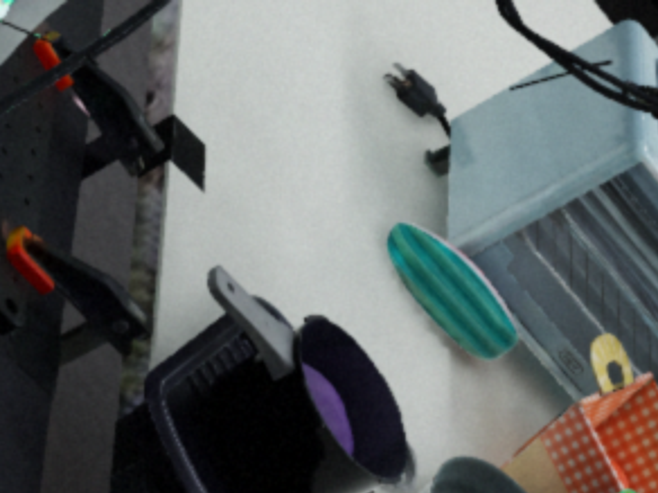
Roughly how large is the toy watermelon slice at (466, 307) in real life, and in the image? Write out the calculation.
Physical size ≈ 13.0 cm
Endpoints: (394, 224), (506, 353)
Apparent size = sqrt((506 - 394)^2 + (353 - 224)^2) = 171 px
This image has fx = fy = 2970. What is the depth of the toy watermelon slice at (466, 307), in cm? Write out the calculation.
Distance = focal length * physical size / apparent size = 2970 * 13.0 / 171 = 225.8 cm
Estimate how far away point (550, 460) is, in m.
2.171
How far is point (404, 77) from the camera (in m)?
2.368
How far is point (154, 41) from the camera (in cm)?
209.3
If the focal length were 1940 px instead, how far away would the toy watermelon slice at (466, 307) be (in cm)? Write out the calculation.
Distance = focal length * physical size / apparent size = 1940 * 13.0 / 171 = 147.5 cm
